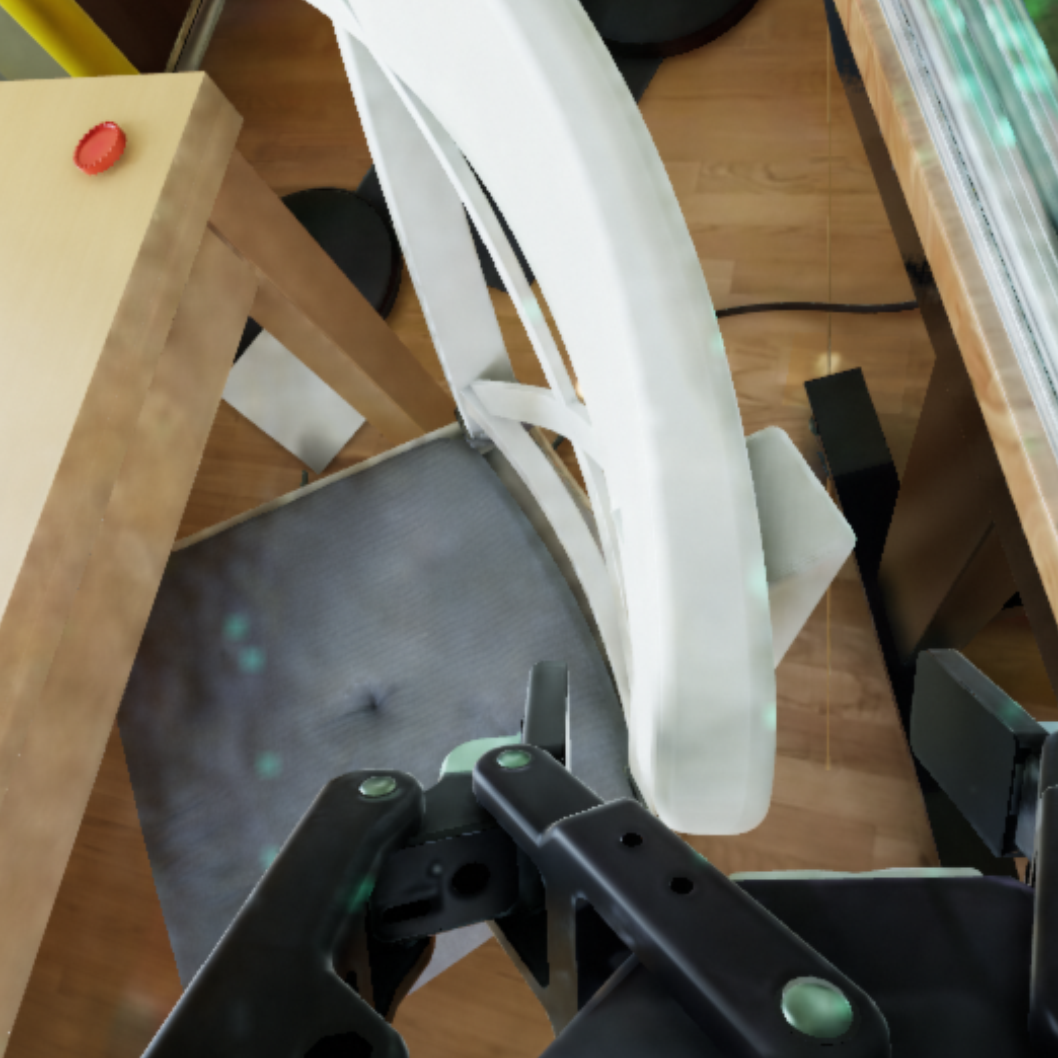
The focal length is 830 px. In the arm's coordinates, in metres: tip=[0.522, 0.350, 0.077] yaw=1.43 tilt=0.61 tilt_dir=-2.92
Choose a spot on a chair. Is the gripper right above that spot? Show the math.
Chair: pixel (410, 5)
Going straight down, the gripper lands at: (738, 693)
Error right in the image ~ -0.091 m
Error up in the image ~ 0.239 m
Image right, in the arm's axes = (cos(yaw), sin(yaw)) = (cos(1.43), sin(1.43)) = (0.140, 0.990)
Image up, in the arm's axes = (-sin(yaw), cos(yaw)) = (-0.990, 0.140)
Move = error right * image right + error up * image up = -0.091 * (0.140, 0.990) + 0.239 * (-0.990, 0.140) = (-0.249, -0.057) m
Goal = tip + move = (0.522, 0.350) + (-0.249, -0.057) = (0.273, 0.293) m
Length of the move = sqrt((-0.249)**2 + (-0.057)**2) = 0.255 m
Lined up (within 0.02 m)? 0.255 >= 0.02, so no
